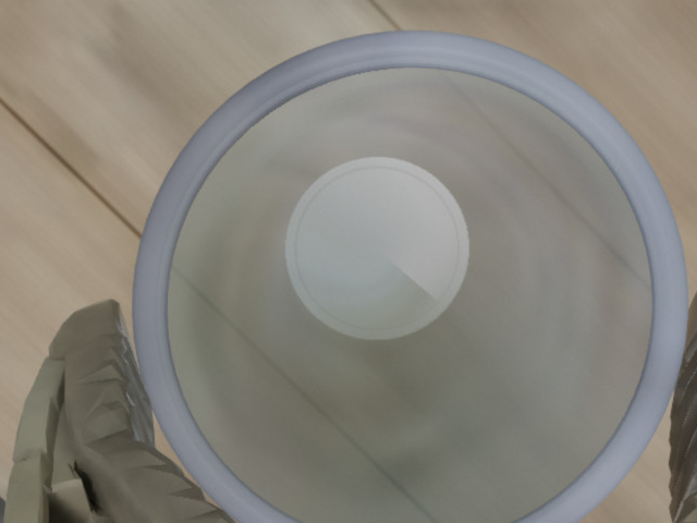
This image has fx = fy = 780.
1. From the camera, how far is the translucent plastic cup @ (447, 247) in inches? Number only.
10.5
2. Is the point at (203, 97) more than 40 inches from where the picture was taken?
No
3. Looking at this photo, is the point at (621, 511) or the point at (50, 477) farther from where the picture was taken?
point at (621, 511)
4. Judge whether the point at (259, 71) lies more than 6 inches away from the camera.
Yes
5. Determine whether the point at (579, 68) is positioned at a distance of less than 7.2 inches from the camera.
No
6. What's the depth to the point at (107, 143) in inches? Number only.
14.6
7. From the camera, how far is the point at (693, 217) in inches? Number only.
14.9
